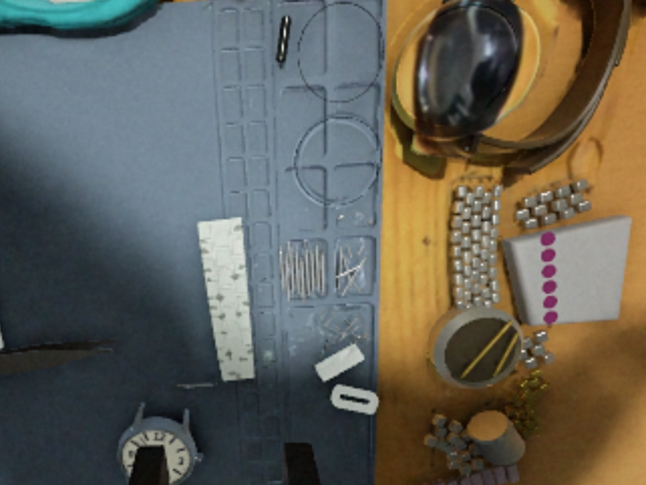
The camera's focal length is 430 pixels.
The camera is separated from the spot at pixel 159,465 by 9.9 centimeters.
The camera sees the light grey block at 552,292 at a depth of 19.7 centimeters.
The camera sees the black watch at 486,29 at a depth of 15.1 centimeters.
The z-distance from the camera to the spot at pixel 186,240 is 16.6 centimeters.
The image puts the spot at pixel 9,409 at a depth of 16.3 centimeters.
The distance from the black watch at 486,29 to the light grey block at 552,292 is 10.7 centimeters.
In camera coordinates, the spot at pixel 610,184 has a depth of 20.4 centimeters.
